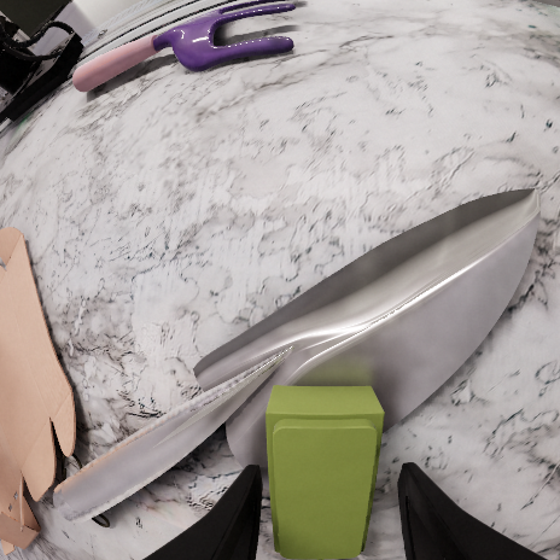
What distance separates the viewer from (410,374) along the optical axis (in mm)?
92

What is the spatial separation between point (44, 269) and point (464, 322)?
25.6 cm

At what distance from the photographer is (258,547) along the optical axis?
0.11 m

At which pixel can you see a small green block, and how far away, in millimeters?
(308, 509), 74 millimeters

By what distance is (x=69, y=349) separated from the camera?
0.16 m

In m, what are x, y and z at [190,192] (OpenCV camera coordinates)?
(-0.046, -0.043, 0.149)

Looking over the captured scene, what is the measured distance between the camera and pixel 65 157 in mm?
206

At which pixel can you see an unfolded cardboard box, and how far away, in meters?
(16, 366), 0.175 meters

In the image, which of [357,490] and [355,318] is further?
[355,318]

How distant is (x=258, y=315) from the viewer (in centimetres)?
12.5

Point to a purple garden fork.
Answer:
(199, 34)

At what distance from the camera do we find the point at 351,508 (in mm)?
73

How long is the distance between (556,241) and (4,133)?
2.089 feet

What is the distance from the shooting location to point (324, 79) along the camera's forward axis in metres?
0.14

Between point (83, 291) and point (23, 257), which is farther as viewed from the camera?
point (23, 257)

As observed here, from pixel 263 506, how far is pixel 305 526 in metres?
0.04

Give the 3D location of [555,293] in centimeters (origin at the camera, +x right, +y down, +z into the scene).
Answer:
(10.8, 0.7, 8.8)

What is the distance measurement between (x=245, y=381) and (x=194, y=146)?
12.3cm

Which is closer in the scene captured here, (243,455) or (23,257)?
(243,455)

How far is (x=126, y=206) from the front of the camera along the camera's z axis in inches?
6.43

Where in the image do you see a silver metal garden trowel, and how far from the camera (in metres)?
[442, 302], 0.089 metres
